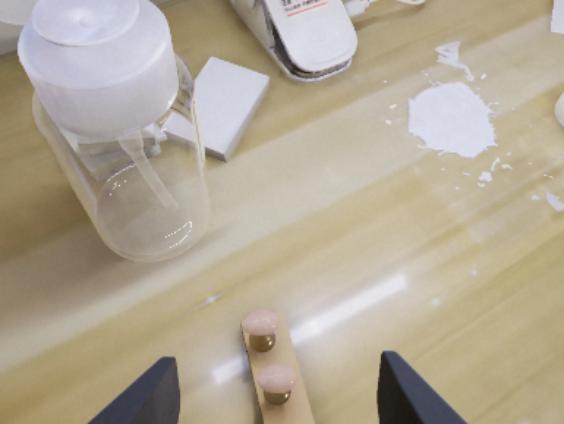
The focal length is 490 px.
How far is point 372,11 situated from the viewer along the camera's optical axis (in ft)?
1.103

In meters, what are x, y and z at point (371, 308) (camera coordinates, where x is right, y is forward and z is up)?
(0.041, 0.227, -0.044)

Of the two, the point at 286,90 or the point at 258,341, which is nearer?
the point at 258,341

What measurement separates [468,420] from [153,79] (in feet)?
0.589

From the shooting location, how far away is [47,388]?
203mm

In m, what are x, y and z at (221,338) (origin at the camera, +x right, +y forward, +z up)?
(-0.027, 0.217, -0.055)

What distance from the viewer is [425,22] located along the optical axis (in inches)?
13.07

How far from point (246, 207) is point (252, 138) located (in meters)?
0.045

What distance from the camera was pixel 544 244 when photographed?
248 mm

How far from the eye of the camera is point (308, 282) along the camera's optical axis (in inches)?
9.13

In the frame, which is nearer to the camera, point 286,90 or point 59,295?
point 59,295

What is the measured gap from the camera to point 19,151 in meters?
0.263

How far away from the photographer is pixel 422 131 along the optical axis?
11.07 inches

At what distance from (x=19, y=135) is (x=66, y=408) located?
153 millimetres

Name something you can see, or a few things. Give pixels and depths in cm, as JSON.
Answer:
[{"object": "clear plastic bottle", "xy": [98, 121], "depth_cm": 15.2}]

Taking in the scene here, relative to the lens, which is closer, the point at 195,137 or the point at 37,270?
the point at 195,137

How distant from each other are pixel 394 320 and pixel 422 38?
7.71 inches

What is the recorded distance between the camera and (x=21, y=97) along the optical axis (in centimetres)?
28.3
